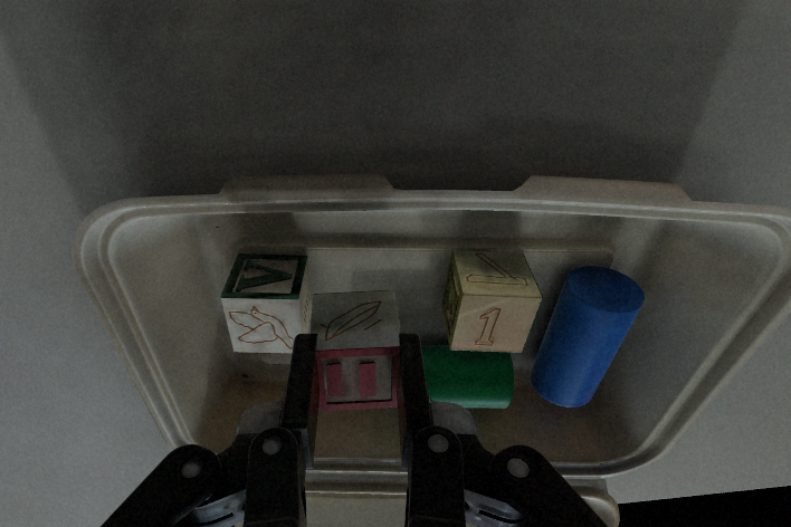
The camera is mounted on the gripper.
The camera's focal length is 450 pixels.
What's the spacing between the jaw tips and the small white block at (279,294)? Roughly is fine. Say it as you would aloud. four centimetres
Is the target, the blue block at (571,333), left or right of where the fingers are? right
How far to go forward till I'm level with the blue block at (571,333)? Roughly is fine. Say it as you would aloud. three centimetres
